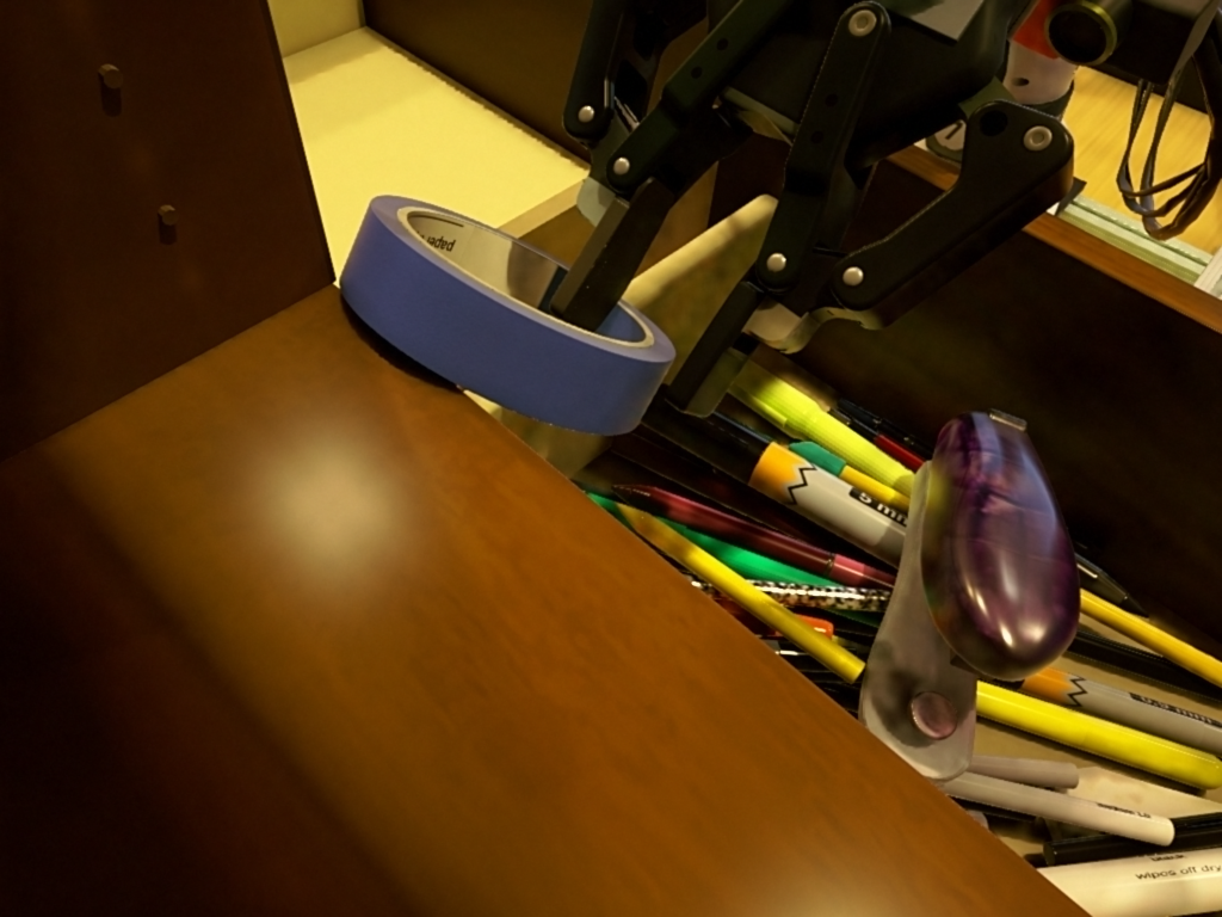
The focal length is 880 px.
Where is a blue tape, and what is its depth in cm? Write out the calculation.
Pixel: (494, 289)
Edge pixels: (353, 244), (653, 395)
Span in pixels = sqrt((653 - 353)^2 + (395 - 244)^2) = 336 px
Physical span ≈ 8.9 cm
Depth = focal length * physical span / span in pixels = 880 * 8.9 / 336 = 23.3 cm
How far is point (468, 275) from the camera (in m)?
0.219
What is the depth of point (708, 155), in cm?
24.8
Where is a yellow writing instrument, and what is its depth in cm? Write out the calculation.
Pixel: (714, 573)
Edge pixels: (614, 503), (859, 674)
Span in pixels = sqrt((859 - 614)^2 + (674 - 503)^2) = 299 px
Physical span ≈ 9.8 cm
Depth = focal length * physical span / span in pixels = 880 * 9.8 / 299 = 28.8 cm
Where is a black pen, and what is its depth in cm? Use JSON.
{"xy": [1128, 656], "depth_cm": 31.3}
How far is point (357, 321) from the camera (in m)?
0.235
